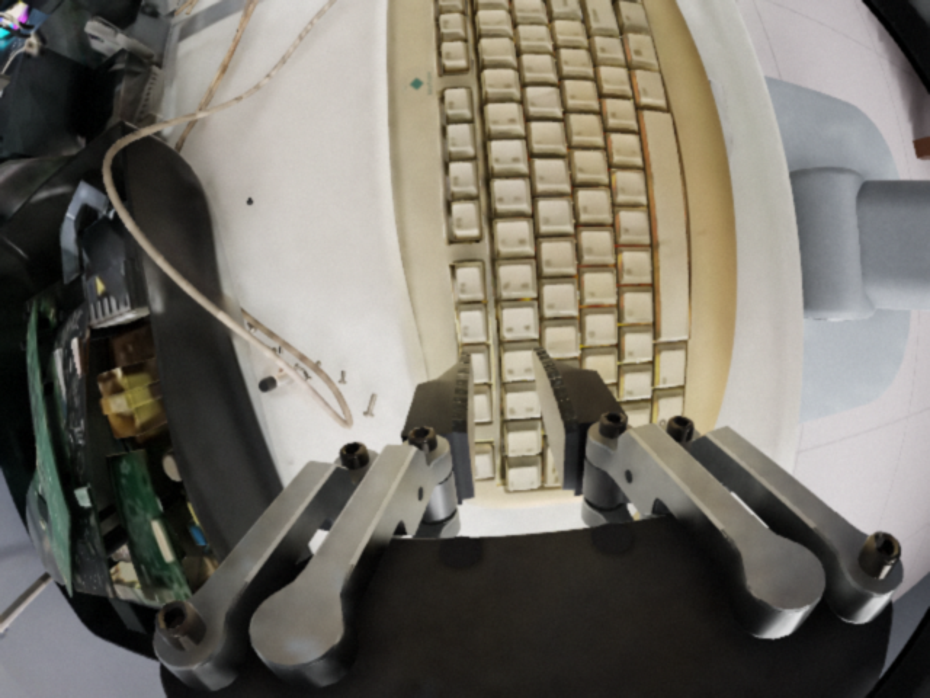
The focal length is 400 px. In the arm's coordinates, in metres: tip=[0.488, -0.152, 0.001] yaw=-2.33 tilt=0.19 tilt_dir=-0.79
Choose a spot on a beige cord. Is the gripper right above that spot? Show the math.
Beige cord: pixel (349, 420)
Where the gripper would land: (496, 345)
Gap right in the image ≈ -0.073 m
Gap up in the image ≈ -0.031 m
Image right, in the arm's axes = (cos(yaw), sin(yaw)) = (cos(-2.33), sin(-2.33)) = (-0.688, -0.725)
Image up, in the arm's axes = (-sin(yaw), cos(yaw)) = (0.725, -0.688)
Move = gap right * image right + gap up * image up = -0.073 * (-0.688, -0.725) + (-0.031) * (0.725, -0.688) = (0.028, 0.074) m
Target = tip + move = (0.488, -0.152) + (0.028, 0.074) = (0.516, -0.078) m
Length of the move = sqrt(0.028^2 + 0.074^2) = 0.079 m
Lined up (within 0.02 m)? 0.079 >= 0.02, so no
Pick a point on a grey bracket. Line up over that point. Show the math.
Grey bracket: pixel (66, 233)
Where the gripper would land: (496, 345)
Gap right in the image ≈ -0.224 m
Gap up in the image ≈ 0.087 m
Image right, in the arm's axes = (cos(yaw), sin(yaw)) = (cos(-2.33), sin(-2.33)) = (-0.688, -0.725)
Image up, in the arm's axes = (-sin(yaw), cos(yaw)) = (0.725, -0.688)
Move = gap right * image right + gap up * image up = -0.224 * (-0.688, -0.725) + 0.087 * (0.725, -0.688) = (0.217, 0.103) m
Target = tip + move = (0.488, -0.152) + (0.217, 0.103) = (0.705, -0.049) m
Length of the move = sqrt(0.217^2 + 0.103^2) = 0.240 m
Already lined up (within 0.02 m)? 0.240 >= 0.02, so no
